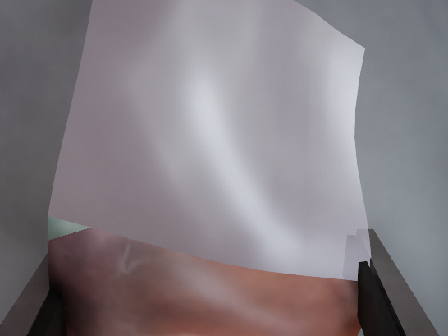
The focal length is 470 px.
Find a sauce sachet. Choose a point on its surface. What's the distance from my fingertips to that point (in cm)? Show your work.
Where the fingertips would meet: at (218, 253), depth ≈ 11.9 cm
Sauce sachet: at (200, 123), depth ≈ 9.2 cm
Forward = object depth - fingertip depth = 9.2 - 11.9 = -2.7 cm
Right of the fingertips ≈ -0.3 cm
Down from the fingertips ≈ -3.2 cm
Distance = √(forward² + right² + down²) = √((-2.7)² + (-0.3)² + (-3.2)²) = 4.2 cm
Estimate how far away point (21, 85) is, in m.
0.15
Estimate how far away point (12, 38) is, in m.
0.15
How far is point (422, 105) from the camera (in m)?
0.15
